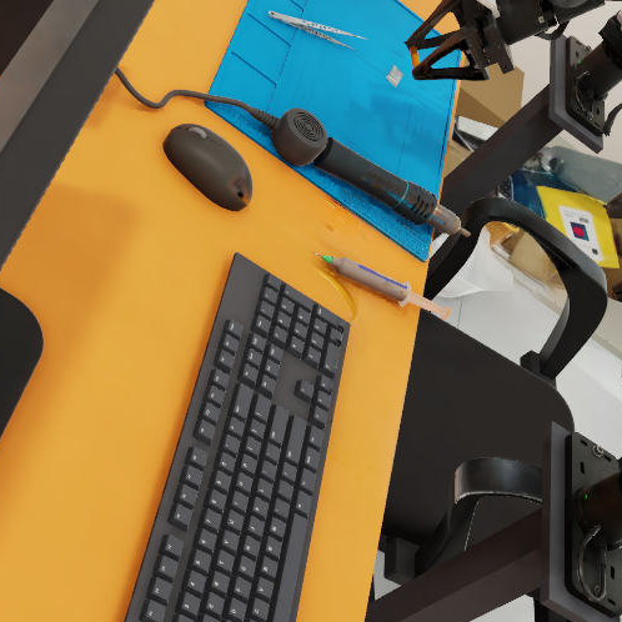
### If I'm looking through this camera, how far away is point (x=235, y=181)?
About 1098 mm.

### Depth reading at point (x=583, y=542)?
About 1091 mm.

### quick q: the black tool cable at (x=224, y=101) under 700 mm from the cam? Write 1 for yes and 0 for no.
0

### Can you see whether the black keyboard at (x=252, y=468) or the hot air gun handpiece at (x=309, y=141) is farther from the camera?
The hot air gun handpiece.

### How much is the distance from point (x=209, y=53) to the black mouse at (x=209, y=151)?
About 193 mm.

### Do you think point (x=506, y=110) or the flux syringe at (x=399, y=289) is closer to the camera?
The flux syringe at (x=399, y=289).

